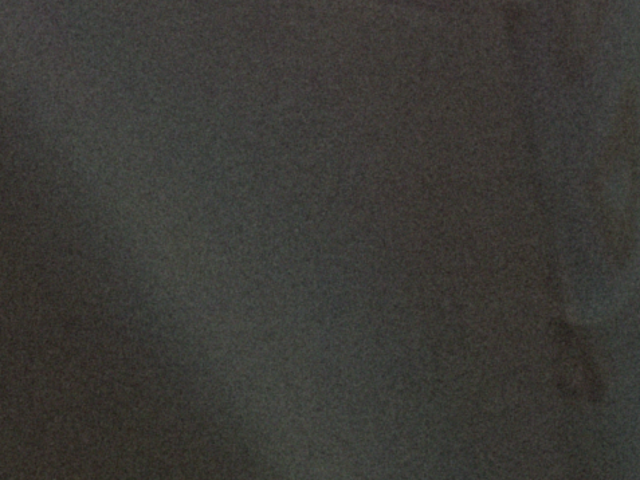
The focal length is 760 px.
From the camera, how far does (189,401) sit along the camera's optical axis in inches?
12.87

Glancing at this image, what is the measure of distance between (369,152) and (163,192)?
111 mm

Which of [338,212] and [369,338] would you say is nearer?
[369,338]

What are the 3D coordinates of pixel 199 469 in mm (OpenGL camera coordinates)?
(-50, -96, -314)

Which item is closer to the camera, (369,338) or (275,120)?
(369,338)

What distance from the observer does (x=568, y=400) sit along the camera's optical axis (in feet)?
1.171

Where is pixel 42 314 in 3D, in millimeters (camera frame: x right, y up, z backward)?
(-116, -32, -329)

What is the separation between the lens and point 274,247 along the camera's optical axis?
0.372 m

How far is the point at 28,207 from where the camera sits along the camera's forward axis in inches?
13.77

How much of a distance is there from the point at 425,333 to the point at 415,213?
6.7 cm

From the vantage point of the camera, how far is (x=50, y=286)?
0.335m

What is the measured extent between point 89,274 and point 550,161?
0.248 m

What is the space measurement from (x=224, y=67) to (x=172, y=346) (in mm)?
155

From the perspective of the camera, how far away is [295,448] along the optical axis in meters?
0.328

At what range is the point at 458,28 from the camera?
0.460m

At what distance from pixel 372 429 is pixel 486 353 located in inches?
2.87

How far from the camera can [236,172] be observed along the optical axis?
0.386 meters

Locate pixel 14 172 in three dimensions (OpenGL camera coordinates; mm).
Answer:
(-134, 29, -356)

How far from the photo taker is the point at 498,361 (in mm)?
368
